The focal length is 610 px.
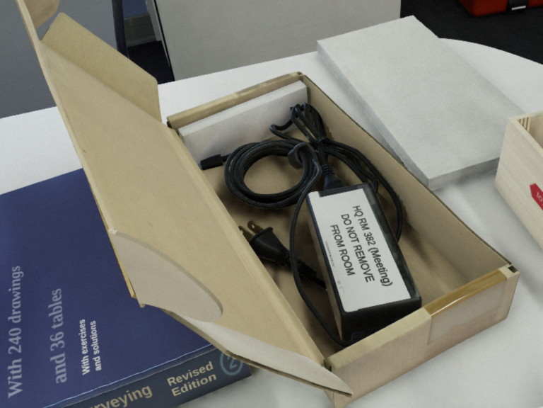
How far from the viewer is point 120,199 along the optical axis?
28.7cm

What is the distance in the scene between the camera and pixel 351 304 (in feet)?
1.113

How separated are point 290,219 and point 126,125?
0.135 m

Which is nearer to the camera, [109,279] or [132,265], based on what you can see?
[132,265]

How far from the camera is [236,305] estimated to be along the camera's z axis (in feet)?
0.958

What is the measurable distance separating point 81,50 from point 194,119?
10.3cm

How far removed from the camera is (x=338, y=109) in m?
0.471

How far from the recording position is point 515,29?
6.729 ft

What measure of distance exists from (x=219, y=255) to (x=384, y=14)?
188.7 cm

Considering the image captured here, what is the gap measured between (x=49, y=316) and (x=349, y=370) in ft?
0.568

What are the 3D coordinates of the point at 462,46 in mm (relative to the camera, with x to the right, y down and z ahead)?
(188, -155, 596)

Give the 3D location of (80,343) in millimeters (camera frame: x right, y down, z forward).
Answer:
(-105, 77, 333)

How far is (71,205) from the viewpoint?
0.417m

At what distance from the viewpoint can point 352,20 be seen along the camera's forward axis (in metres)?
2.030

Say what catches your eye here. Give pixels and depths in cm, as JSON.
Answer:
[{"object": "black power adapter cable", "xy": [292, 229], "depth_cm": 39.6}, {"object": "white rectangular slab", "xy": [453, 128], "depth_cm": 48.3}]

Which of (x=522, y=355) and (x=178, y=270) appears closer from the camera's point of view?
(x=178, y=270)

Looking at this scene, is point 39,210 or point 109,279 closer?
point 109,279

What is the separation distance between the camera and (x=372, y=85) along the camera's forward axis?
1.767 ft
